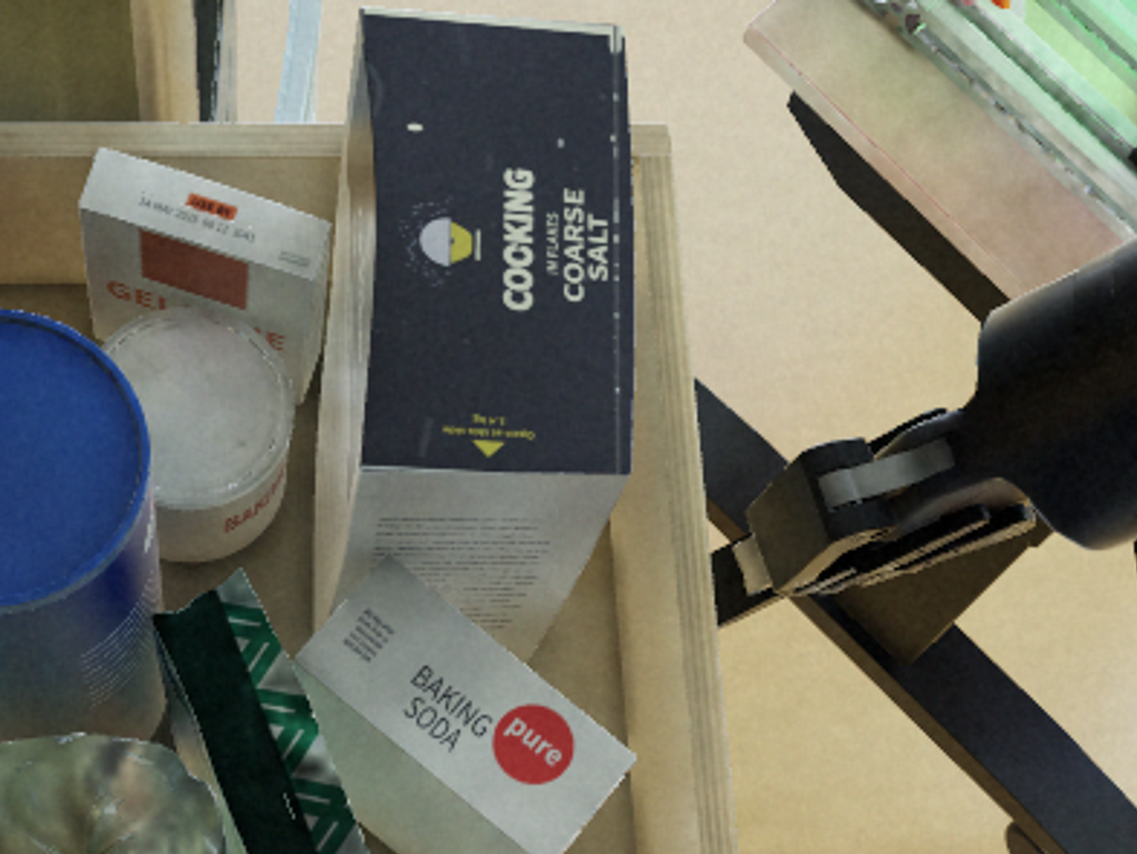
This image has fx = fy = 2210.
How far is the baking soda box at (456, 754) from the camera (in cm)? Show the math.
Actual size: about 8.8 cm
Endpoints: (314, 637), (569, 848)
Apparent size = sqrt((569 - 314)^2 + (848 - 637)^2) = 331 px
Distance = focal length * actual size / apparent size = 2210 * 8.8 / 331 = 58.8 cm
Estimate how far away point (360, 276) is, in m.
0.60
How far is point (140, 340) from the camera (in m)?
0.67
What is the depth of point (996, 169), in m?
1.29
